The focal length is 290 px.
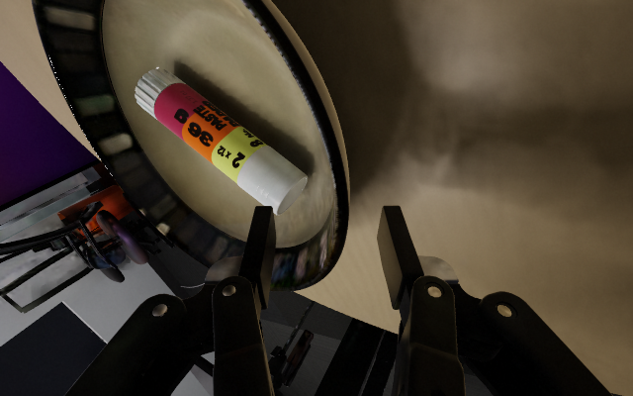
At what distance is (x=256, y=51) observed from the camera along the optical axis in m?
0.15

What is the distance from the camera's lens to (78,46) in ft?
0.55

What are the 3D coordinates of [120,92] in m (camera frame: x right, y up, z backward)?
(-0.133, 0.071, -0.197)

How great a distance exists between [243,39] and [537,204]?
6.37 inches

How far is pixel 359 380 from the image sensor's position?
1.767ft

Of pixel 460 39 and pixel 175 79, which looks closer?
pixel 460 39

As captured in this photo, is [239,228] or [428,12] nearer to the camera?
[428,12]

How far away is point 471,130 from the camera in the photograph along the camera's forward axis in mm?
130

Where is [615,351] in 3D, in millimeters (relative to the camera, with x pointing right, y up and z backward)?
(159, -82, -155)

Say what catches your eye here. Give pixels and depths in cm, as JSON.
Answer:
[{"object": "glue stick", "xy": [178, 101], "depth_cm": 16.8}]

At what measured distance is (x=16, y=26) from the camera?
292mm

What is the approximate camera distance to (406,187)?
0.538 ft

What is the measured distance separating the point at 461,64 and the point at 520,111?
0.03 metres

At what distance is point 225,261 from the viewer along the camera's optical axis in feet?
0.34

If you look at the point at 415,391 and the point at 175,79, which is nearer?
the point at 415,391

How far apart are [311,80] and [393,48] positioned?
5.9 centimetres

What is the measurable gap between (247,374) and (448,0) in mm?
138

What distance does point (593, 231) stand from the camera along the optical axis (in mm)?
128
